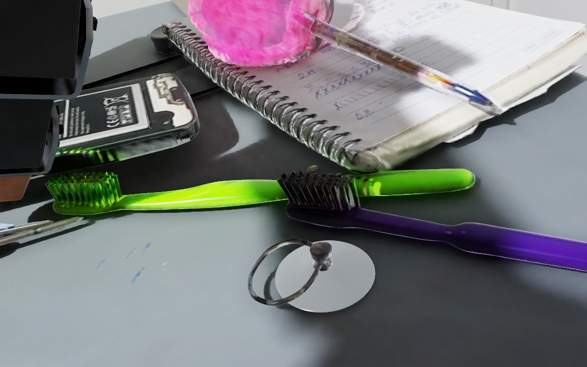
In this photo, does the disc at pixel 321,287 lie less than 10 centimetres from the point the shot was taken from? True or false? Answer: False
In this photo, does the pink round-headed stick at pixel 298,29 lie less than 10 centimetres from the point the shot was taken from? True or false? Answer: False
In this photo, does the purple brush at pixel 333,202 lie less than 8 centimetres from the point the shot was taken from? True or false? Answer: False
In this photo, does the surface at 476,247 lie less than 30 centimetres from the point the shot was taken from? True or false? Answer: True
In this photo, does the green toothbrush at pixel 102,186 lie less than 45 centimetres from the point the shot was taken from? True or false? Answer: True
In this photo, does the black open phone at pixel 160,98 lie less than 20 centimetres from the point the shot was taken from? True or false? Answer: False
